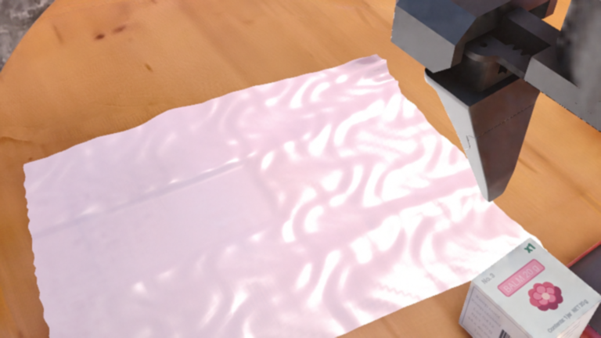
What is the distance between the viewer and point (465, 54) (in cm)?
26.9

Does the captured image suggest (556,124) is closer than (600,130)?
No

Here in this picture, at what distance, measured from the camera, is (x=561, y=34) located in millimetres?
235

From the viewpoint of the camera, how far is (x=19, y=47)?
528 mm

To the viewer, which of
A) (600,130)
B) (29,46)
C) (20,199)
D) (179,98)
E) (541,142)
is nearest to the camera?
(600,130)

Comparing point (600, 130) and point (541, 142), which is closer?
point (600, 130)

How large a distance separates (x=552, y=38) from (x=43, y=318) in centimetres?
28.9

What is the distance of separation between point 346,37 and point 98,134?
0.650ft

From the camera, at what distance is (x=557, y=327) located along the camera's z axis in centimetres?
32.0

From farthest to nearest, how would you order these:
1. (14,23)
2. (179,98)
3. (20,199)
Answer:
(14,23)
(179,98)
(20,199)

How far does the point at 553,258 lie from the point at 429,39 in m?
0.142

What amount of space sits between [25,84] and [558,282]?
1.245ft

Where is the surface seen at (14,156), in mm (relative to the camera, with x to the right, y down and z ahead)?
(-187, -8, 453)

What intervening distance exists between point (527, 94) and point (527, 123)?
0.057ft

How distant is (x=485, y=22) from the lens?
265 millimetres

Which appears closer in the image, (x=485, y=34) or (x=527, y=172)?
(x=485, y=34)

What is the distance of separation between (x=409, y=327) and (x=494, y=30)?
16.7 centimetres

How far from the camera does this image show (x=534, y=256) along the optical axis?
0.346 meters

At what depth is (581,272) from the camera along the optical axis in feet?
1.228

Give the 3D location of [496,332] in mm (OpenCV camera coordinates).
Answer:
(96, 80, 341)

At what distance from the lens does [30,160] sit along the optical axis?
451 millimetres

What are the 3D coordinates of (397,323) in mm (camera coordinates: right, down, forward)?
(51, 82, 369)

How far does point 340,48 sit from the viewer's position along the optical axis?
20.58 inches
